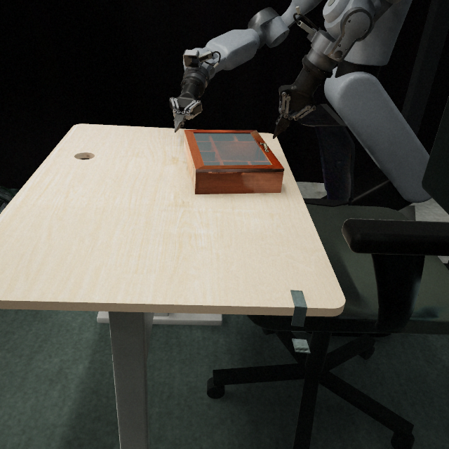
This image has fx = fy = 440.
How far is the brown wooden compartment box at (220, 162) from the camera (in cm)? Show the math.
Actual span ≈ 22.0 cm
Edges: (186, 162), (279, 162)
Span in the image = 279 - 186 = 93 px
Distance from the camera = focal length * actual span / span in the image = 440 * 22.0 / 93 = 104.1 cm
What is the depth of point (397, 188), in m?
1.46
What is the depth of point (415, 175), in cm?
142.7
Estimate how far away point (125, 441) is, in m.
0.92
